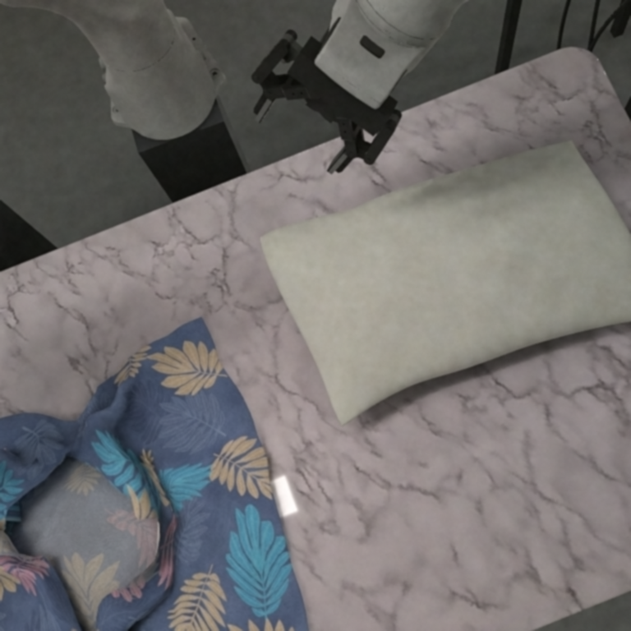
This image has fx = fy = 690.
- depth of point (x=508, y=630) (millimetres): 780
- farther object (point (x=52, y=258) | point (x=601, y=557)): point (x=52, y=258)
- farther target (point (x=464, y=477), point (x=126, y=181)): point (x=126, y=181)
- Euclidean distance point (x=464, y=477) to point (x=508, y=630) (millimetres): 173
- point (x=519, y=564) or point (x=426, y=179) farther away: point (x=426, y=179)
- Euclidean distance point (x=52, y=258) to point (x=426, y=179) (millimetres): 554
